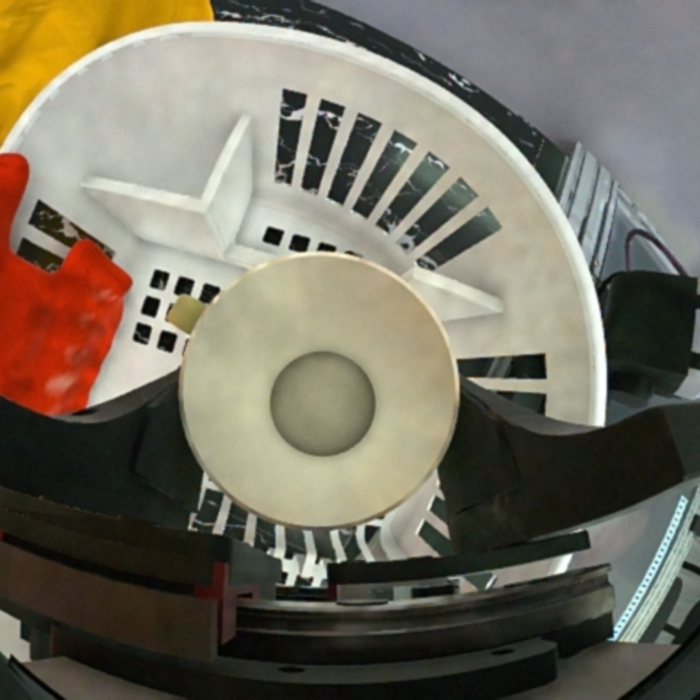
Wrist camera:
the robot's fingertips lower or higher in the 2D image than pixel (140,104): lower
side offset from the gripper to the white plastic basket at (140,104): left by 10.7 centimetres
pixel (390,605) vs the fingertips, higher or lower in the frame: lower
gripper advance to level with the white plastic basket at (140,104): 12.7 centimetres
